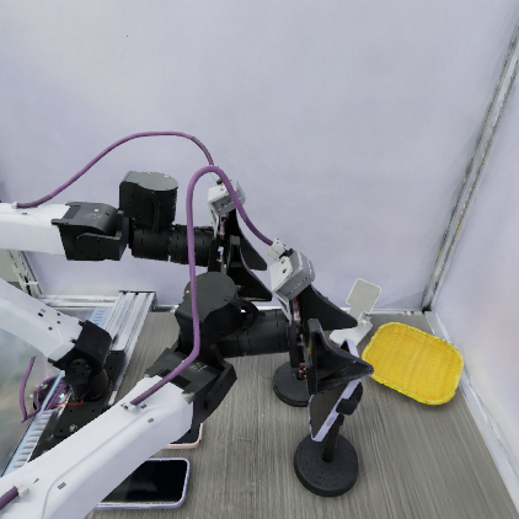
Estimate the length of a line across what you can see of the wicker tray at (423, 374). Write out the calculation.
True span ≈ 20.1 cm
Opposite edges: (369, 341), (458, 383)
Apparent span = sqrt((458 - 369)^2 + (383 - 341)^2) = 98 px
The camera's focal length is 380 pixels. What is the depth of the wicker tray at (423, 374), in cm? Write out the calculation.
Distance = focal length * true span / apparent span = 380 * 20.1 / 98 = 77.9 cm
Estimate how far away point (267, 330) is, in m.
0.459
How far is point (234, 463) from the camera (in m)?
0.651
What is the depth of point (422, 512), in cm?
60.7
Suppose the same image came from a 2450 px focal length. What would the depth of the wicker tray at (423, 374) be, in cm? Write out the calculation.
Distance = focal length * true span / apparent span = 2450 * 20.1 / 98 = 502.5 cm
